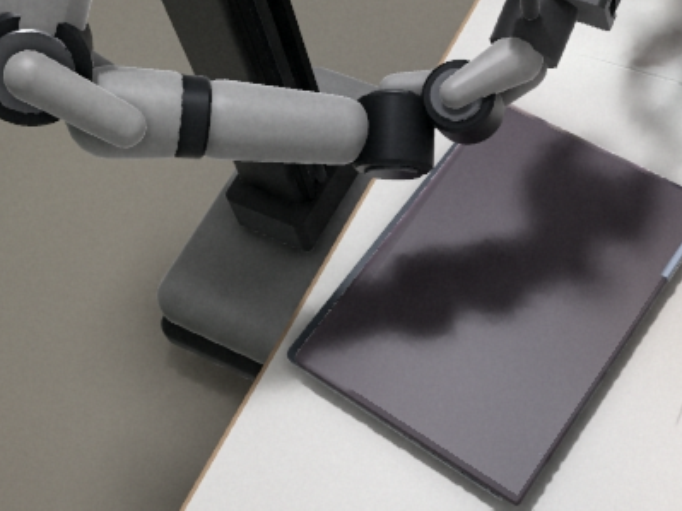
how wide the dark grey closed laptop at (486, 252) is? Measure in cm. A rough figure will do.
24 centimeters

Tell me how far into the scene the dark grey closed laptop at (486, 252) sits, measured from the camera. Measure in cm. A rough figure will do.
115 centimeters

